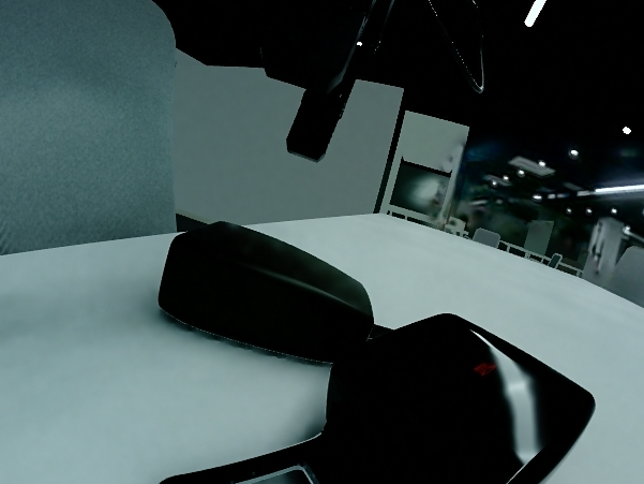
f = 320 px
Operator: How far apart are the surface at (x=598, y=385) and the surface at (x=332, y=321) in real space, point to point (centimeters)? Roughly is fine.
Robot: about 17 centimetres
Operator: How much distance separates the camera from the surface at (x=332, y=321) (centimeters)? Roughly is fine.
Robot: about 10 centimetres
Operator: From the camera's point of view, is the black seat belt buckle at (x=311, y=314) more than 5.1 centimetres away? Reply YES or NO.
Robot: YES
Operator: Is the surface at (x=54, y=369) less than 10 centimetres away from where the picture was taken? Reply YES or NO.
Robot: YES
Operator: Can you estimate how far the surface at (x=53, y=104) is from the black seat belt buckle at (x=311, y=314) (centimeters)? Roughly is fine.
Robot: about 22 centimetres
Operator: From this vantage point, how far off is the surface at (x=89, y=136) (centimeters)? Roughly is fine.
Robot: about 18 centimetres
